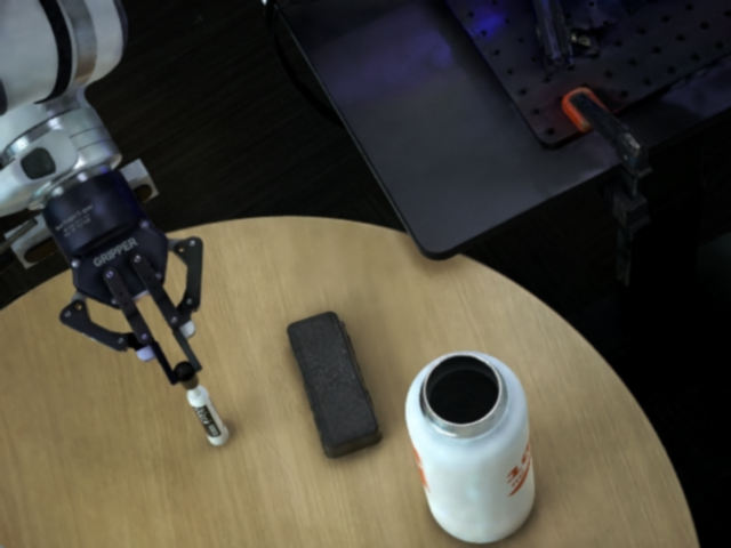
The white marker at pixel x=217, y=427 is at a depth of 1.39 meters.
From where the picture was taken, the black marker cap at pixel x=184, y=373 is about 1.29 meters away.
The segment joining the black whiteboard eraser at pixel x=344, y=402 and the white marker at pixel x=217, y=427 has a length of 0.11 meters.
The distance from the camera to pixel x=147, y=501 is 1.40 meters.
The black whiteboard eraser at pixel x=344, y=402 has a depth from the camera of 1.39 meters.
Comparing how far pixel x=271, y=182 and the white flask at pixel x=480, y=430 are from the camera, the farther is pixel x=271, y=182.
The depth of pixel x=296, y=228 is 1.51 meters.
